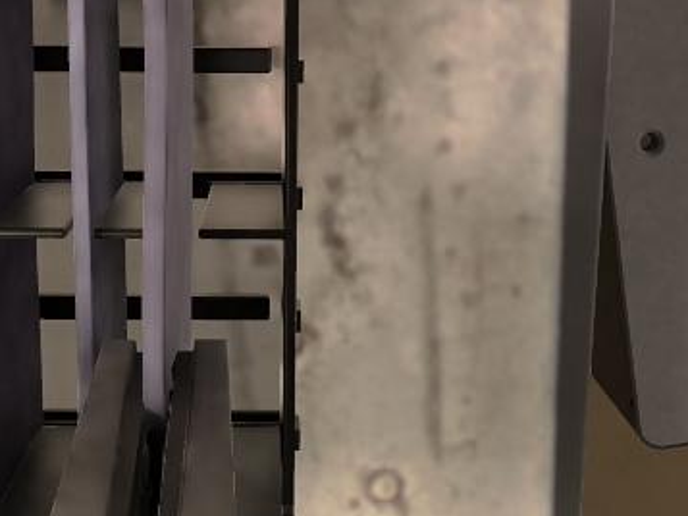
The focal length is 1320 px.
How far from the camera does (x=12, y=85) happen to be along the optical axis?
0.217 meters

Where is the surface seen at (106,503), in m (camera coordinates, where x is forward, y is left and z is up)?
(0.136, 0.024, -0.025)

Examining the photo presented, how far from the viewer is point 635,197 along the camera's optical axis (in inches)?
23.86

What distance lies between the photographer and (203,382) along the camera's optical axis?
0.503 feet

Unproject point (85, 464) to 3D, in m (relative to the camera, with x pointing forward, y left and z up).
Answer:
(0.141, 0.028, -0.022)

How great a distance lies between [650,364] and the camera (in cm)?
62.4

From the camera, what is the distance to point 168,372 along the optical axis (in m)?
0.156

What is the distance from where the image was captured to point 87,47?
18.7cm

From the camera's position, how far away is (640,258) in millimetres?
613

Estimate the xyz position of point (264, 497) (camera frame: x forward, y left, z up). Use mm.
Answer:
(215, 13, -39)

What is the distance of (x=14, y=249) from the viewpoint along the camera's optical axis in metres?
0.223

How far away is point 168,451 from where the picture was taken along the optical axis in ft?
0.472
